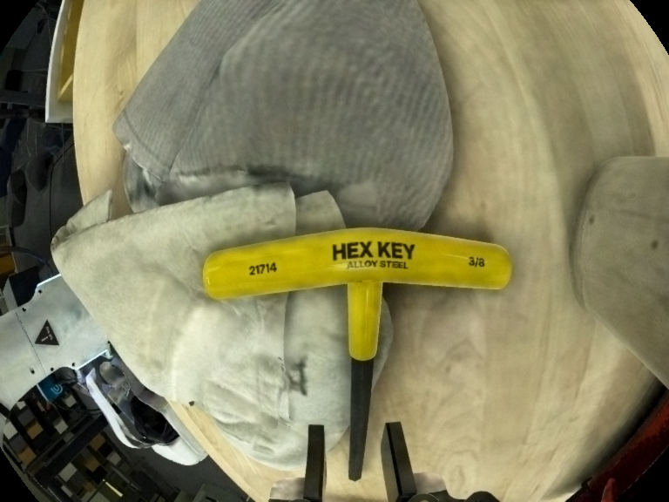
depth order the spot at column 506, row 308 vs the spot at column 210, row 192 - farther = the spot at column 506, row 308
the spot at column 506, row 308 to the spot at column 402, row 87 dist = 11.7 cm
camera-to-spot at column 394, row 305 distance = 13.0 cm
spatial distance the spot at column 210, row 192 to the spot at column 550, row 310 = 18.2 cm
straight-line distance the spot at column 135, row 342 to the spot at column 409, row 490 = 17.0 cm
camera-to-spot at column 402, row 87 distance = 7.7 cm
